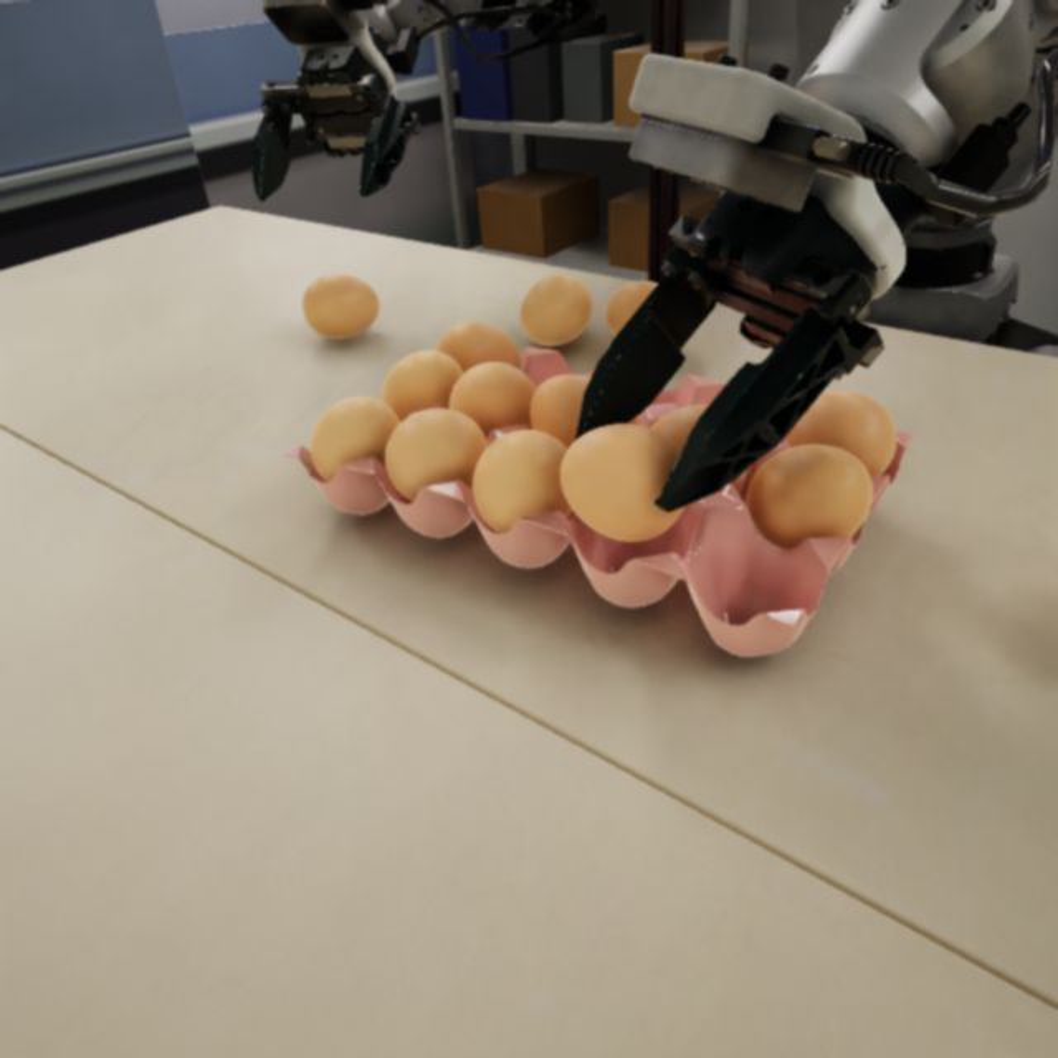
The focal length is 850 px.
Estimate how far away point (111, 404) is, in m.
0.532
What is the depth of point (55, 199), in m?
1.377
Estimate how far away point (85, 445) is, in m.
0.487
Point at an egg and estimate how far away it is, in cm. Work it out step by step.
Position in the image: (602, 495)
Edges: (618, 424), (625, 542)
Size in the image = √((625 − 618)² + (542 − 424)²) = 118 px
Actual size ≈ 4.1 cm
Depth = focal length × actual size / size in the image = 850 × 4.1 / 118 = 29.5 cm
